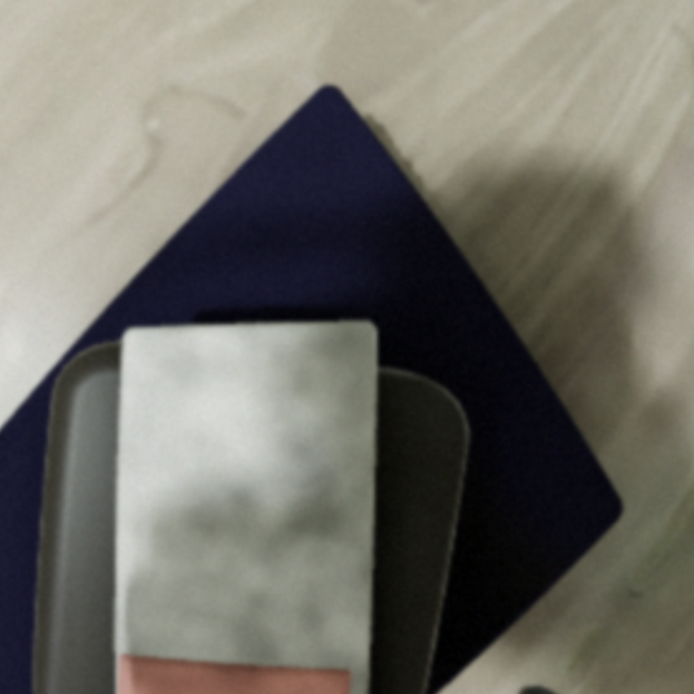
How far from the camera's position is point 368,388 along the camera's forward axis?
0.14m

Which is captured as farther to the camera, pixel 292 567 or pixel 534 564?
pixel 534 564

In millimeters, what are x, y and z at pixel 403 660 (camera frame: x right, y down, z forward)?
(12, 63, 147)

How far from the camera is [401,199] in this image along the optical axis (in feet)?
0.57

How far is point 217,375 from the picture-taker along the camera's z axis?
0.13m

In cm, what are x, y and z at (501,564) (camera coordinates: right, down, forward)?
(3.8, 5.2, 18.0)

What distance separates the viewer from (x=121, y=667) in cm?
13.0

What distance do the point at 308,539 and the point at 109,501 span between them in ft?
0.13

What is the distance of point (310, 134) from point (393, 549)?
3.63 inches

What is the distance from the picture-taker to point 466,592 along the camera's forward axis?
17.9cm

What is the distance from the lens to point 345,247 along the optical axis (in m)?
0.17

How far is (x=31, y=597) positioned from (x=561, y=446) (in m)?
0.13

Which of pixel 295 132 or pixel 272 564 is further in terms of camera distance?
pixel 295 132

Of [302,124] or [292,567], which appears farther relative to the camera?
[302,124]

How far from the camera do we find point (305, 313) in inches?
6.74

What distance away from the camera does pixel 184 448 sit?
13.1 centimetres

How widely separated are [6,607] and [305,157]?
12.7cm
